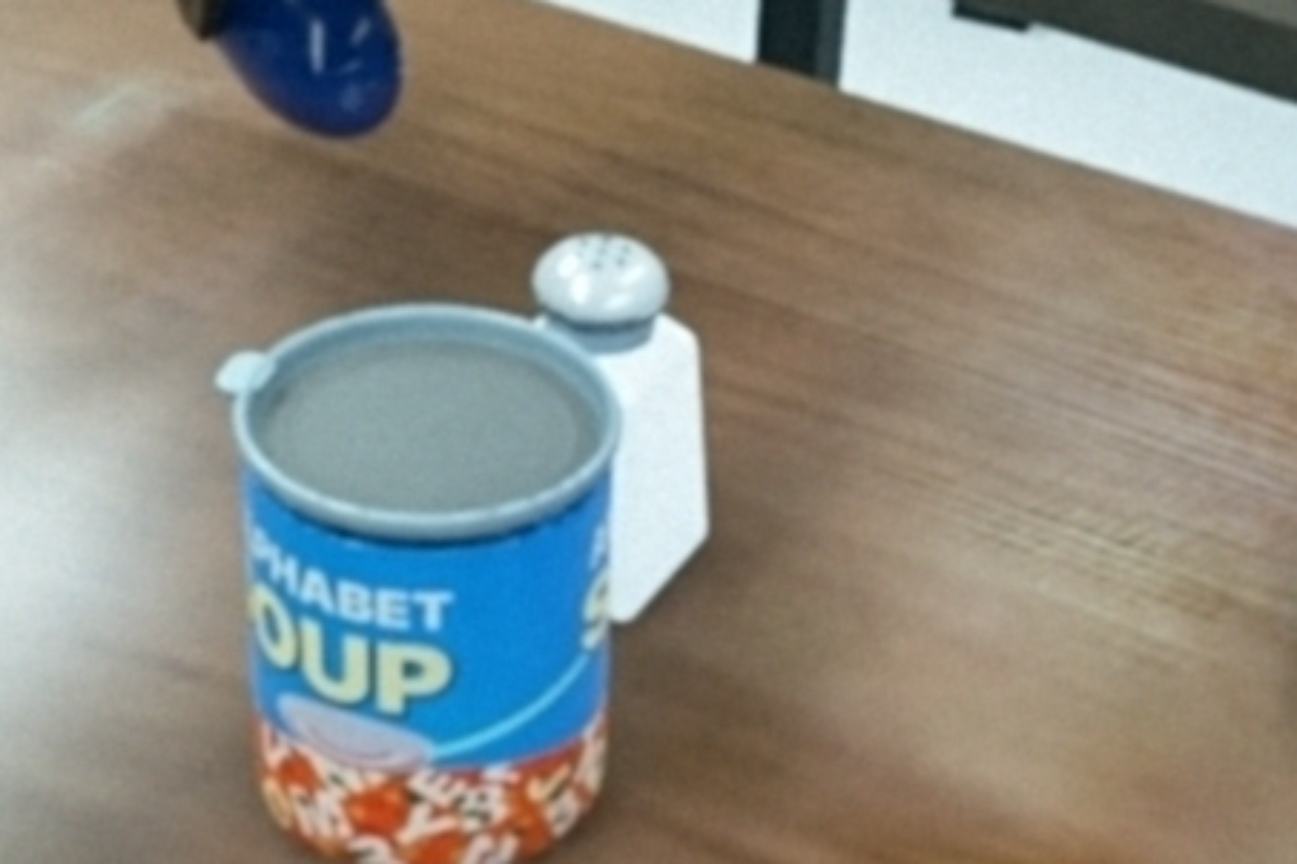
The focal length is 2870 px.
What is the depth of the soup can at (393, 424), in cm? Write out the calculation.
True size: about 6.7 cm
Edge pixels: (235, 424), (622, 424)
Size in pixels = 622 - 235 = 387 px
Depth = focal length * true size / size in pixels = 2870 * 6.7 / 387 = 49.7 cm
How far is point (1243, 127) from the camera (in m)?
2.400
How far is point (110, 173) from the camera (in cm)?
72.3
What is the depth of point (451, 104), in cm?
77.0
